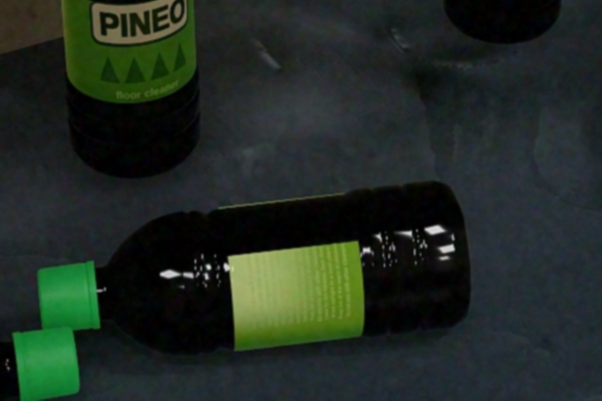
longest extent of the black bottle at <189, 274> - 0.167 m
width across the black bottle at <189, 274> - 0.064 m
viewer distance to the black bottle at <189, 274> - 0.831 m
